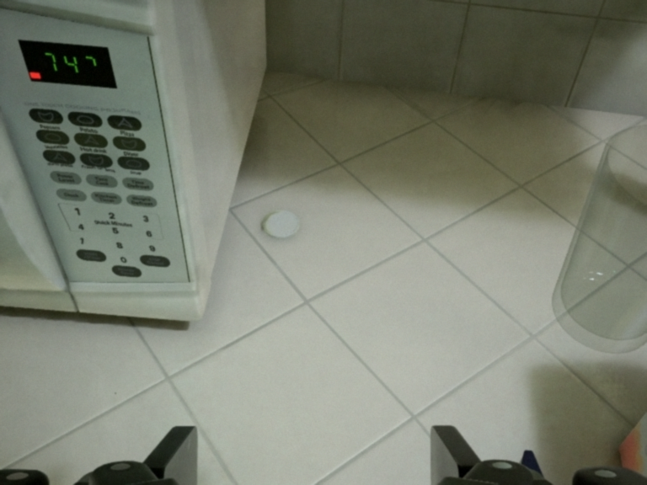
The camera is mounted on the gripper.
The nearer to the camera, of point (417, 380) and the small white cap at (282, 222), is point (417, 380).
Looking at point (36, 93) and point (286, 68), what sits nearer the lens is point (36, 93).
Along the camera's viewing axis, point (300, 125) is 0.60 metres out.
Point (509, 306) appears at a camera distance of 0.47 metres.
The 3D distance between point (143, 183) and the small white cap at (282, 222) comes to 0.19 metres.
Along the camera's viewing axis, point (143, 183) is 0.33 metres out.
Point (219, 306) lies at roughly 0.46 metres from the camera.
